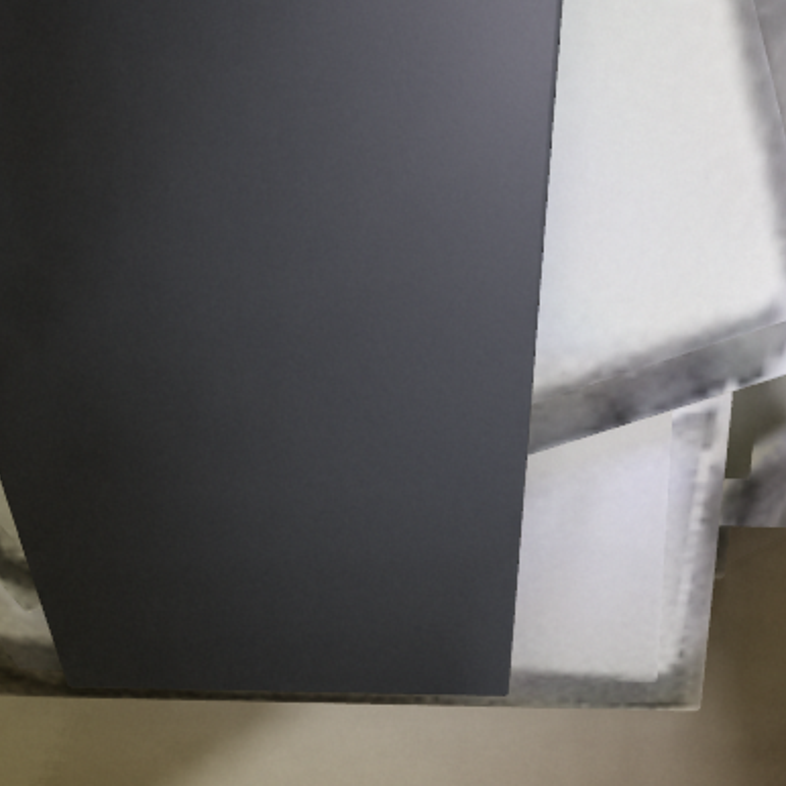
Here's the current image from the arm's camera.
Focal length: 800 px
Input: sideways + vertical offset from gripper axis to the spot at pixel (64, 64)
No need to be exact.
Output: 3 centimetres left / 3 centimetres up.
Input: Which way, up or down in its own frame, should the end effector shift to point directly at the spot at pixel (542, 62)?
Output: Up.
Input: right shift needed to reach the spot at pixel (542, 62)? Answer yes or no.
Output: Yes.
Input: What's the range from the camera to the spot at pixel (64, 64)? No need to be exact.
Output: 8 centimetres.
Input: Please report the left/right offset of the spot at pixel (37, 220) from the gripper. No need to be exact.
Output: 4 centimetres left.
